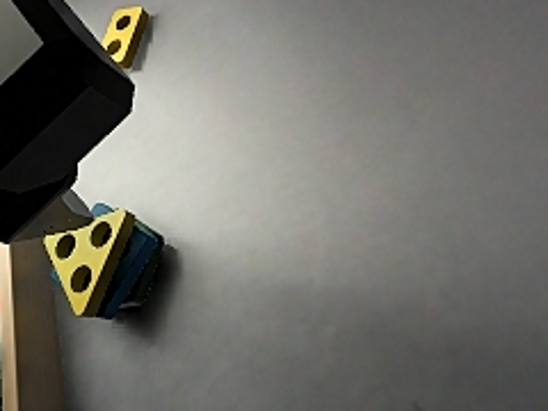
Tell me if the yellow triangle seen at <85, 302> is beyond 400 mm from the camera. (Y/N)
N
Which is closest to the camera between point <245, 135> and point <466, 197>?
Point <466, 197>
From the camera, how far is point <450, 236>?
191 mm
Which is nearest the camera out of point <473, 325> and point <236, 302>?
Point <473, 325>
I'd like the distance from the camera to point <183, 343>.
221 mm
How far is the yellow triangle seen at <85, 302> from point <473, 325>?
161 mm
